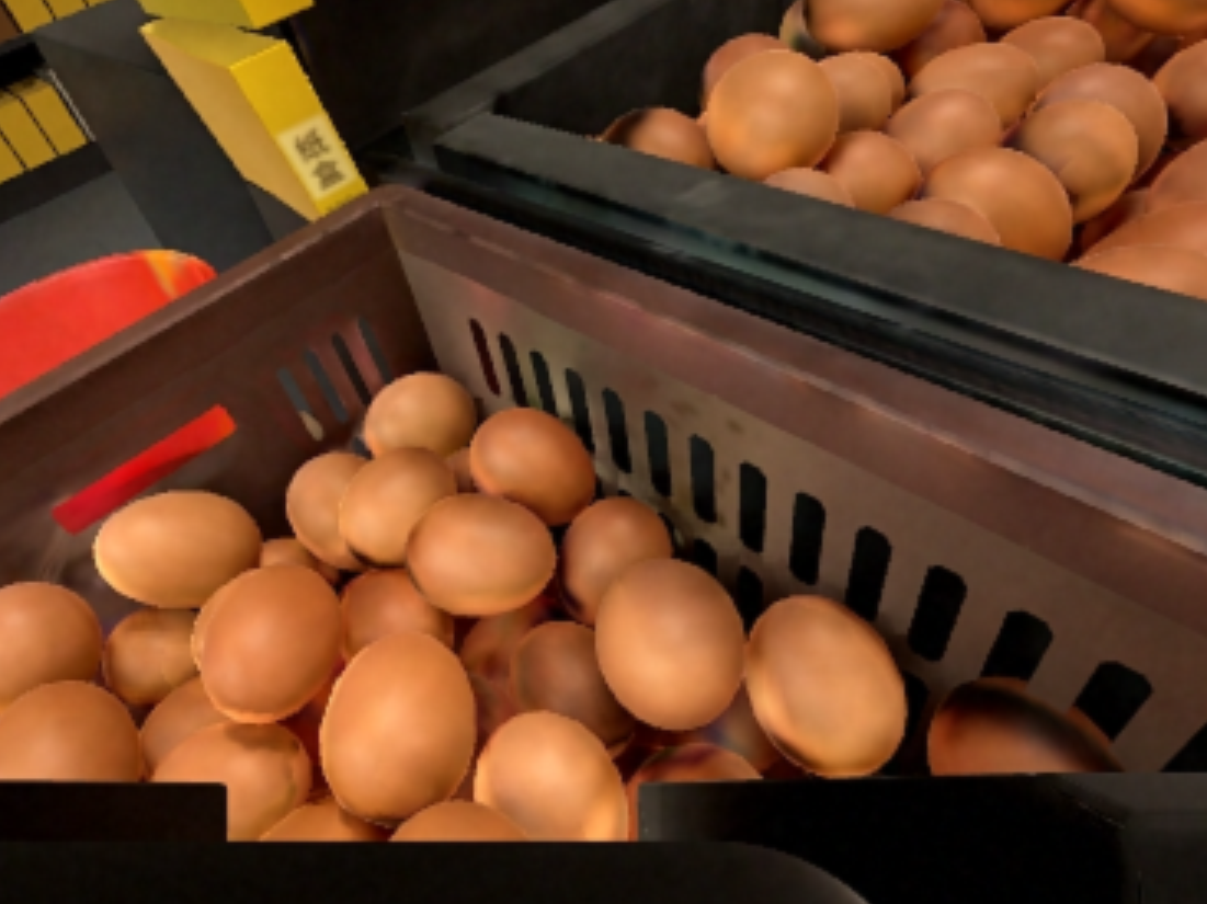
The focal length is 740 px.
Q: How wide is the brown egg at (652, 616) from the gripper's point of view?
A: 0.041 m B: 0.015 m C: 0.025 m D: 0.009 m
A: A
